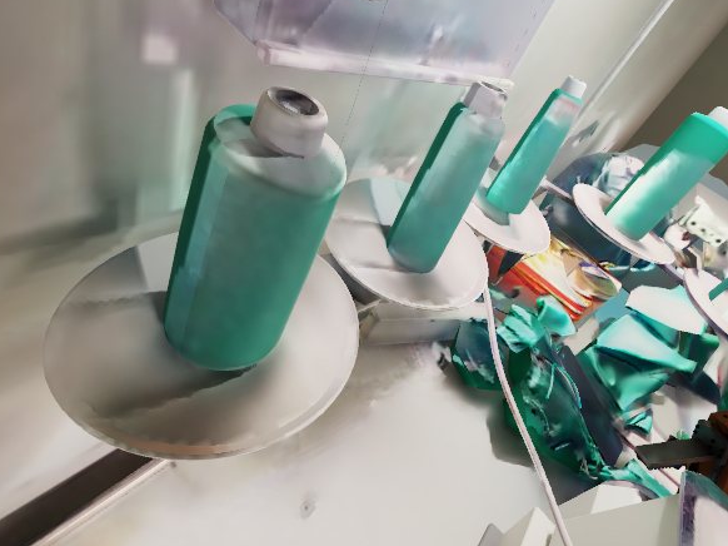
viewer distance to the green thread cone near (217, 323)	0.164 metres
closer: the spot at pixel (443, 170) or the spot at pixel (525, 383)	the spot at pixel (443, 170)
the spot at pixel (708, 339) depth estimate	0.784 metres
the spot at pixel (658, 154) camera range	0.380 metres
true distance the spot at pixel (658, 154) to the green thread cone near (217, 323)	0.414 metres
